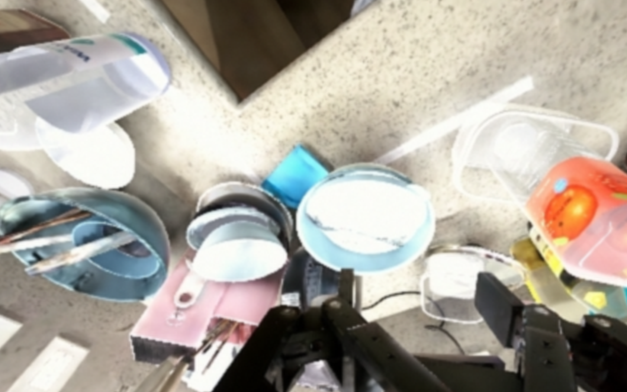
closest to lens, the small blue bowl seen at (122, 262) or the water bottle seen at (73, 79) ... water bottle
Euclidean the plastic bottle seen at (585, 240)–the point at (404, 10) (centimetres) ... 32.6
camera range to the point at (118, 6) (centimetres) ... 42.2
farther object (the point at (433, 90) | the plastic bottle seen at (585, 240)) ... point at (433, 90)
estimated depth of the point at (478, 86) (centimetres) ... 38.8
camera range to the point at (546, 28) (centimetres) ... 34.1
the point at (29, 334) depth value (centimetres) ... 62.8
